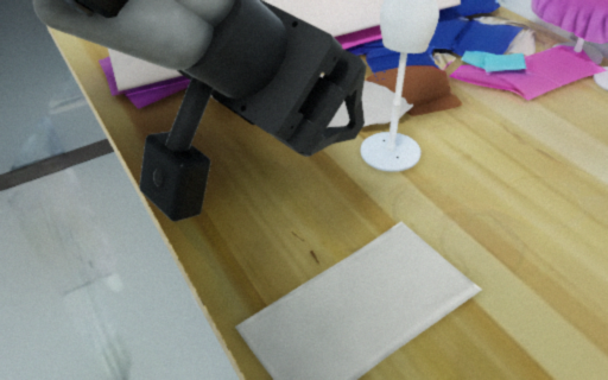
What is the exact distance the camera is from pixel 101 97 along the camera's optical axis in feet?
2.225

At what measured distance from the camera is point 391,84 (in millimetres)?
668

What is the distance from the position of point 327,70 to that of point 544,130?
38.9 centimetres

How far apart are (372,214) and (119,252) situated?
1.108m

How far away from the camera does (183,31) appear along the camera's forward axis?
27.3cm

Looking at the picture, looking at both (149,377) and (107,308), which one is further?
(107,308)

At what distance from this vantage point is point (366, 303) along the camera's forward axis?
0.446 metres

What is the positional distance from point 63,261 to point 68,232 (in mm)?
108

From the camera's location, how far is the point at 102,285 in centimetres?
138.9

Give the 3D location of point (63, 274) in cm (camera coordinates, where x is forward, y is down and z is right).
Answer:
(141.8, 21.8, -61.8)

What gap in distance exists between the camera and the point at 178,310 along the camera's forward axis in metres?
1.328

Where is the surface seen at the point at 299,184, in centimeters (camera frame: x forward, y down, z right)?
(55.4, -0.5, -0.4)

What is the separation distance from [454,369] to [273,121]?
0.231 metres

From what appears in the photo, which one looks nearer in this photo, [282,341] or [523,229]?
[282,341]

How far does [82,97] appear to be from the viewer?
201.6 cm

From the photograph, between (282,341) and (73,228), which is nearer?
(282,341)

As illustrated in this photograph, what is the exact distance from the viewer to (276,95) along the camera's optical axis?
1.033 ft
